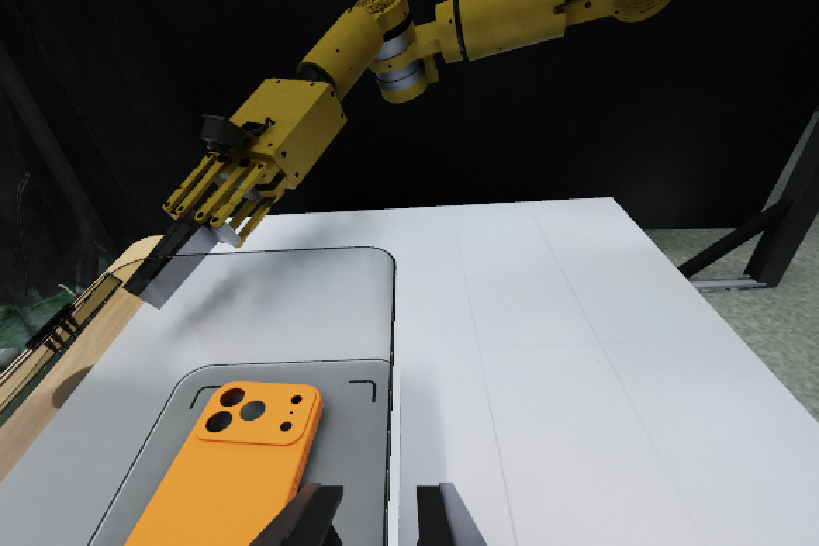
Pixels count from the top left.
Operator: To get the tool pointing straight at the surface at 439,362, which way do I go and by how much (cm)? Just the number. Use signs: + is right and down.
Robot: [3.3, -4.4]
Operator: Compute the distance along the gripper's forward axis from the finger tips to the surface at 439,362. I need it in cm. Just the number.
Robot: 17.5
